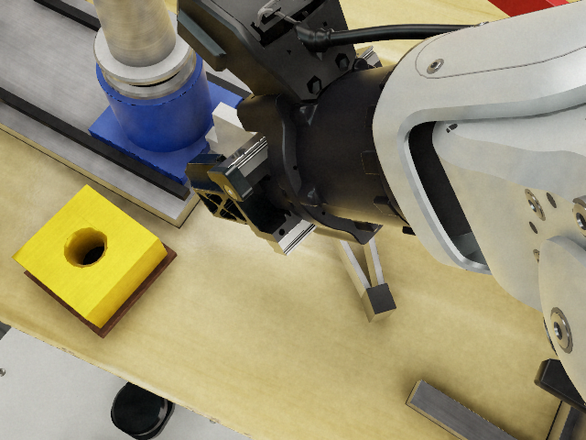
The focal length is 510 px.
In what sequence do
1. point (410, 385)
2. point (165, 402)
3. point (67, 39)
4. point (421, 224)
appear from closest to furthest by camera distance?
1. point (421, 224)
2. point (410, 385)
3. point (67, 39)
4. point (165, 402)

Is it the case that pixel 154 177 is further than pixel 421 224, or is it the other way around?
pixel 154 177

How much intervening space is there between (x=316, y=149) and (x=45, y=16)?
9.83 inches

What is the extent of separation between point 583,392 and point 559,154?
31mm

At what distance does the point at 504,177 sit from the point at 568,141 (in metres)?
0.014

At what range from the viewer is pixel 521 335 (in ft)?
0.831

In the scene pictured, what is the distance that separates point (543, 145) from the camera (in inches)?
3.00

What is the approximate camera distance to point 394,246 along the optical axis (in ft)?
0.889

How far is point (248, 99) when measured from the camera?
0.175m

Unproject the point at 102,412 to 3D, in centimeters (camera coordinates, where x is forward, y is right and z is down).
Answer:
(73.5, -27.6, 27.9)

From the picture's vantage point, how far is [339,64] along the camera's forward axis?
162 mm

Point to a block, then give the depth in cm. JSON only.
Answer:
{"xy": [91, 250], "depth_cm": 26.0}

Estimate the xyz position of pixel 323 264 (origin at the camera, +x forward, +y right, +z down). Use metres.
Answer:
(0.266, 0.016, 0.023)

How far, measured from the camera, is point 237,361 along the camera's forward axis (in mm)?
245

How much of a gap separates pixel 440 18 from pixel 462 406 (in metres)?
0.244

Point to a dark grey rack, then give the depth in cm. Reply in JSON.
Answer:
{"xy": [448, 411], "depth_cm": 22.8}

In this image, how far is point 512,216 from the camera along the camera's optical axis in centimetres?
8.9

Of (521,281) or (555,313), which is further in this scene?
(521,281)

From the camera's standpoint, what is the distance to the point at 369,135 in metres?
0.131
